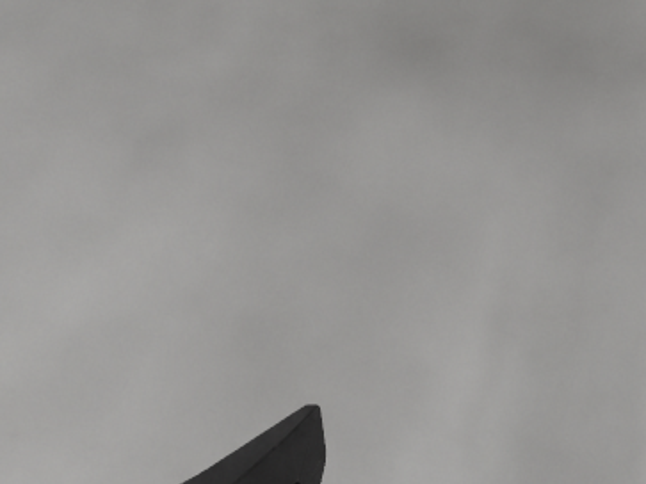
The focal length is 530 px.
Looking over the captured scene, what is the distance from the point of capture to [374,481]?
385 millimetres

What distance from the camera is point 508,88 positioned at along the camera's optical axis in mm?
508

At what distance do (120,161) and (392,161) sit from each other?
9.56 inches

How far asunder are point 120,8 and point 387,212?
377 mm

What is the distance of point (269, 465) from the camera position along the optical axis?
0.091 metres

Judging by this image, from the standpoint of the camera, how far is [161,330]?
18.30 inches

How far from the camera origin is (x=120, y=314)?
47.7 cm

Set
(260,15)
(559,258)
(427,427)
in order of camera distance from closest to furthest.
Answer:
(427,427) → (559,258) → (260,15)

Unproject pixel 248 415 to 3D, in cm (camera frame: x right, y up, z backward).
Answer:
(-4.7, -12.6, -42.3)

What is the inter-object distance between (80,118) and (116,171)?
0.075m

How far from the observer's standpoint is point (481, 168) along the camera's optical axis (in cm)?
47.4

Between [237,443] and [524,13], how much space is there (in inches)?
19.77

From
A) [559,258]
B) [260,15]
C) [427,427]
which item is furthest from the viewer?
[260,15]

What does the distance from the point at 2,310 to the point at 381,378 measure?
299 mm

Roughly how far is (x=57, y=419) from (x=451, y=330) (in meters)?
0.289

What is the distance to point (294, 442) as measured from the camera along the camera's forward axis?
100 millimetres

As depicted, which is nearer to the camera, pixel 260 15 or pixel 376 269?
pixel 376 269

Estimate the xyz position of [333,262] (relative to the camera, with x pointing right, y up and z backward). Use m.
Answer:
(0.014, -0.017, -0.462)

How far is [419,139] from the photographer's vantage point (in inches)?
19.66

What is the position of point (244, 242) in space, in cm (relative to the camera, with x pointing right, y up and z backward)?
(-5.8, 0.0, -48.5)

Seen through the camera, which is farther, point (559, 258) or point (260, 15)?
point (260, 15)

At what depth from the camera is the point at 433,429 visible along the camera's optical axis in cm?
39.0
